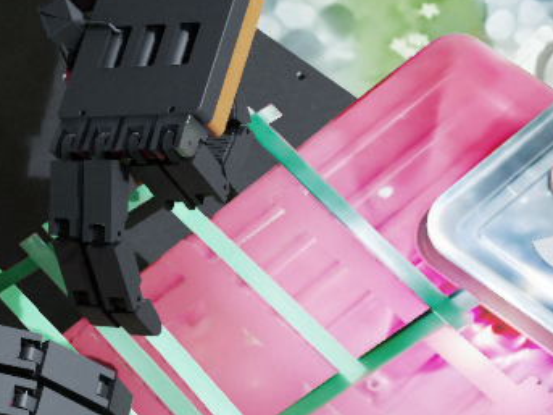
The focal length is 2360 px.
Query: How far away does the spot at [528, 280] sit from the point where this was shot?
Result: 5.8 ft.
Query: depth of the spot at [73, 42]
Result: 5.7 ft.
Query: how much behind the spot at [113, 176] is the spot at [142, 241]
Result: 0.9 ft.
